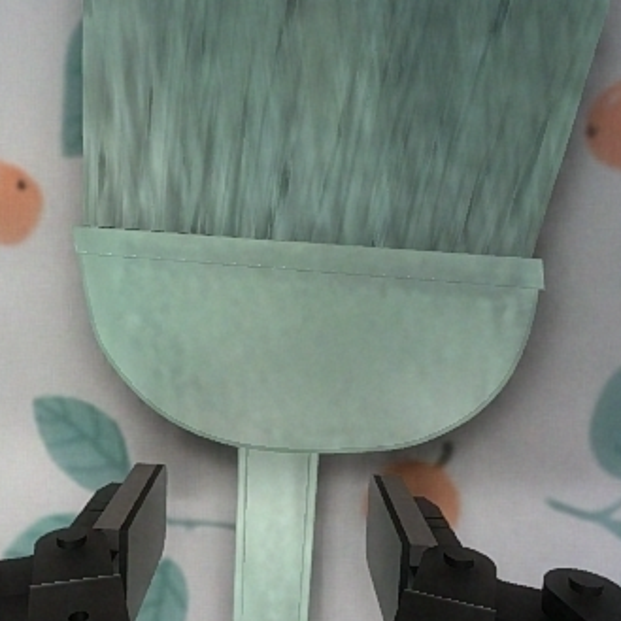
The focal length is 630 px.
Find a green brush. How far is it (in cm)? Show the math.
Pixel: (438, 123)
Edge pixels: (86, 305), (530, 328)
Apparent size = sqrt((530 - 86)^2 + (328 - 305)^2) = 445 px
True size: about 10.5 cm
Depth = focal length * true size / apparent size = 630 * 10.5 / 445 = 14.9 cm
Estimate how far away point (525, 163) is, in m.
0.144
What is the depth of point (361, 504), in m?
0.164
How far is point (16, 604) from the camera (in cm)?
10.1
